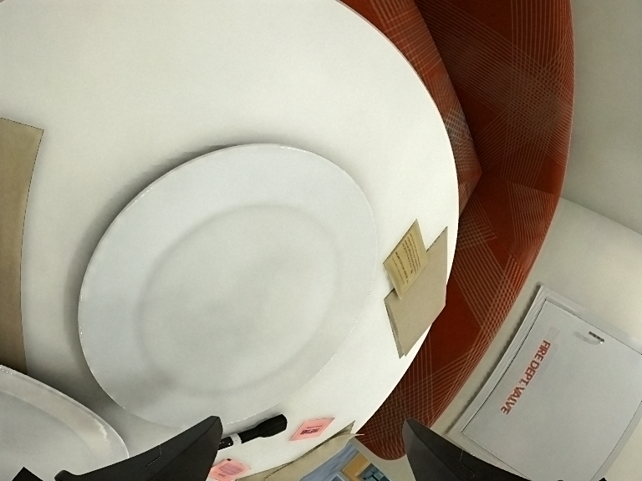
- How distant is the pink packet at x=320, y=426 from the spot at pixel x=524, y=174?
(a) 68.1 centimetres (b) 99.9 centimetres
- b
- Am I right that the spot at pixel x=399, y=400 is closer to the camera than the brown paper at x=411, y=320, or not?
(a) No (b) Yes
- a
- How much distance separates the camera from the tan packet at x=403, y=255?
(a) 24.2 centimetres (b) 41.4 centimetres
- a
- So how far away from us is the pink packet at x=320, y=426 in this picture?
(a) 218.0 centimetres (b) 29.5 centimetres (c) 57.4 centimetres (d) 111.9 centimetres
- b
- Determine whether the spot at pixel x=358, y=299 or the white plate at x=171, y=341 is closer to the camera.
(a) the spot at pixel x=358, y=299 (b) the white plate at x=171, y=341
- b
